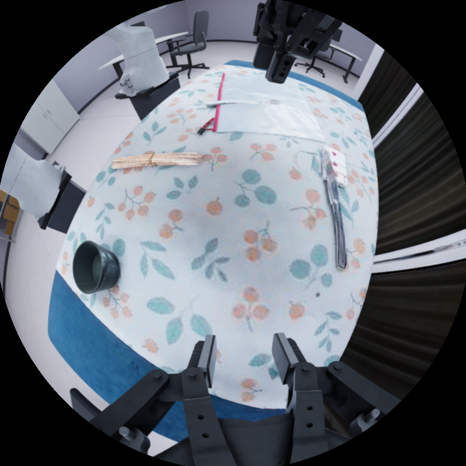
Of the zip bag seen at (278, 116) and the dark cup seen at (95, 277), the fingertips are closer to the dark cup.
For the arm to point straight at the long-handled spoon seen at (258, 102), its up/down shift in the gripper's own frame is 38.6 cm up.
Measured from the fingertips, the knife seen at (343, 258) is 19.1 cm away.
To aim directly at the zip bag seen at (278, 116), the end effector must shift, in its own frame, up.
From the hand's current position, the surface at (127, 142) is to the left.
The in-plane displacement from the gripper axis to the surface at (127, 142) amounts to 25.4 cm left and 29.0 cm up.
